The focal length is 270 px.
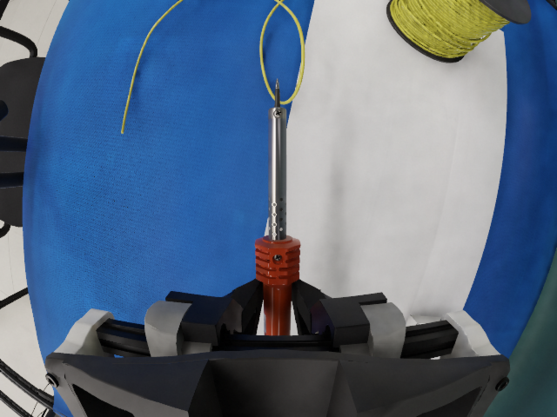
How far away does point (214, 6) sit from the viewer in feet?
0.66

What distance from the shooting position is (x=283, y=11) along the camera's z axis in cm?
20.2

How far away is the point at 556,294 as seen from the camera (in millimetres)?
216

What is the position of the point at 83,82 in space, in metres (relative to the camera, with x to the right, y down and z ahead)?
(-0.205, -0.133, 0.209)

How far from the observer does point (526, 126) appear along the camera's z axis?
21.4 cm

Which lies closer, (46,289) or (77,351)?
(77,351)

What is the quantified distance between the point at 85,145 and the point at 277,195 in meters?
0.22

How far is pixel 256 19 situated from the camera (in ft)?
0.67

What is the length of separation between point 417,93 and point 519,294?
0.30 metres

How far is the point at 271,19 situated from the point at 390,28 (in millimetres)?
109

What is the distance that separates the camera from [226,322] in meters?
0.08

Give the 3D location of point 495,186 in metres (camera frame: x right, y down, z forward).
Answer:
(0.218, -0.022, 0.207)

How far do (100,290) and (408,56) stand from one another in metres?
0.39

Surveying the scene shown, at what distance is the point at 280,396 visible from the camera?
53 millimetres

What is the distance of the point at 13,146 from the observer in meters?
0.19

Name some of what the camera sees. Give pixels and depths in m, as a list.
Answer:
- red soldering iron (269, 266): 0.139 m
- yellow wire (262, 33): 0.198 m

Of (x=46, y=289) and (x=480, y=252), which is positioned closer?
(x=480, y=252)

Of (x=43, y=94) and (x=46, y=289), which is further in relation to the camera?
(x=46, y=289)
